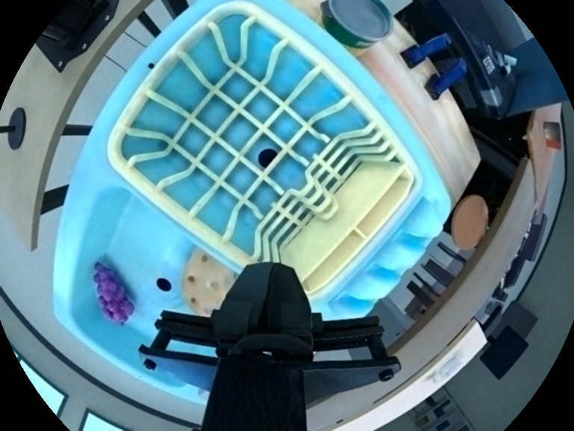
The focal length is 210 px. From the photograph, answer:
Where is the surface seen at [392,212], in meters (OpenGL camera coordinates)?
(0.071, 0.002, -0.130)

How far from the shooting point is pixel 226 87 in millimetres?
142

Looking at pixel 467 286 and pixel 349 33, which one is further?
pixel 467 286

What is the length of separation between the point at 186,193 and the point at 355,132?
0.403 feet

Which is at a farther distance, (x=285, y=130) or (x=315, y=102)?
(x=285, y=130)

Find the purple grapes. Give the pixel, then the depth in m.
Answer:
(111, 304), 0.148 m

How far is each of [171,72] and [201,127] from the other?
0.05 meters

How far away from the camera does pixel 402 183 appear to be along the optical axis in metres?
0.13

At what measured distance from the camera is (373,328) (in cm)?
7.4

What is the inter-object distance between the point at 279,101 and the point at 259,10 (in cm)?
7.3

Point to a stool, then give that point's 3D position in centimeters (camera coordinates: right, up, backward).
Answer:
(466, 231), at (78.6, -7.1, -68.8)

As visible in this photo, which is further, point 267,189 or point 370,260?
point 267,189

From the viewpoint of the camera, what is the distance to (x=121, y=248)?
0.17 metres

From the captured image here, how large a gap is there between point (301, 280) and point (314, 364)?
7.9cm

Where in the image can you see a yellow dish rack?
[386,194]

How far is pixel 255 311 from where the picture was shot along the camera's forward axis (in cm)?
7.8

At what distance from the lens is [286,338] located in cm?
6.1

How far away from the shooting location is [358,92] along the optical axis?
0.10 metres

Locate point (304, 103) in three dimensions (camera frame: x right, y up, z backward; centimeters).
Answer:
(1.4, 9.0, -15.3)

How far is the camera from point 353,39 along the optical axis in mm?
130

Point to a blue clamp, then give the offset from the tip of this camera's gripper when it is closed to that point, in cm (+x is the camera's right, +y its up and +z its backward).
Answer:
[454, 72], offset (21.0, 20.9, -3.6)
